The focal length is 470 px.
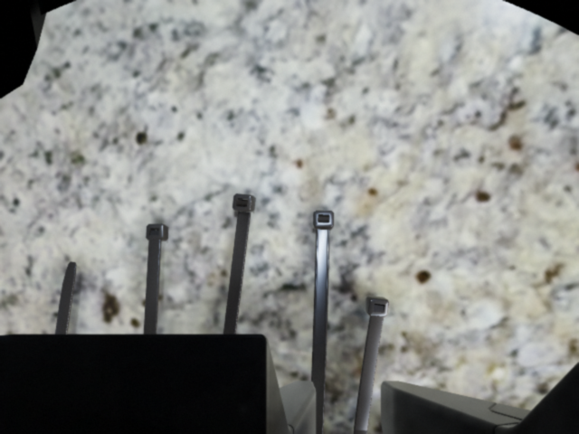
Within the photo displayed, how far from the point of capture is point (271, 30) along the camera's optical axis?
0.552ft

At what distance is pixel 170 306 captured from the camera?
18.1cm

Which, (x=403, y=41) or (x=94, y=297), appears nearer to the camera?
(x=403, y=41)

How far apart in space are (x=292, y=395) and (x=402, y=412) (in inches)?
0.88

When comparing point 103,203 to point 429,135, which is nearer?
point 429,135

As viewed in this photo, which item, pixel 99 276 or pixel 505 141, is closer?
pixel 505 141

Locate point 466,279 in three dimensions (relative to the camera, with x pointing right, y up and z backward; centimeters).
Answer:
(6.0, -2.1, -16.0)

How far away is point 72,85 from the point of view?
7.26 inches

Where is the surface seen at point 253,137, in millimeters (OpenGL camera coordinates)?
(-13, 29, -171)

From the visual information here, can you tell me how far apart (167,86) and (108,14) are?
0.037 meters

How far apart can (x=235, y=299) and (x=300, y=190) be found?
0.150 ft

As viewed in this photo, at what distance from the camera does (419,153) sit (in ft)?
0.526

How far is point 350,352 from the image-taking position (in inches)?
6.64

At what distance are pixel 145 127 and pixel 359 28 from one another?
0.086 meters

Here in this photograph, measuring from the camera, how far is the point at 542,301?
0.509 ft

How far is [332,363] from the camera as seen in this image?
0.170 m

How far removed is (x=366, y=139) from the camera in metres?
0.164

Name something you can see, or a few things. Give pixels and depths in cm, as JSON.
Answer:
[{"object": "zip tie", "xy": [321, 281], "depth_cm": 16.1}]
